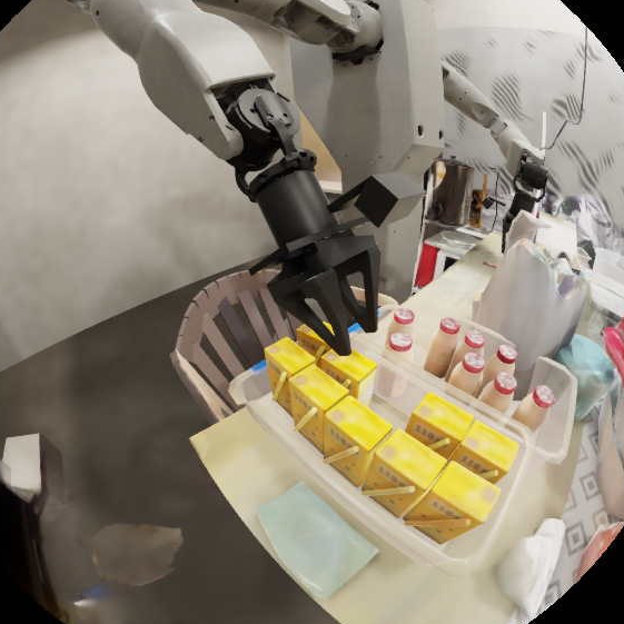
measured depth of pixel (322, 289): 0.189 m
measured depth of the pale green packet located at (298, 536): 0.171 m
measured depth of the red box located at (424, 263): 1.435 m
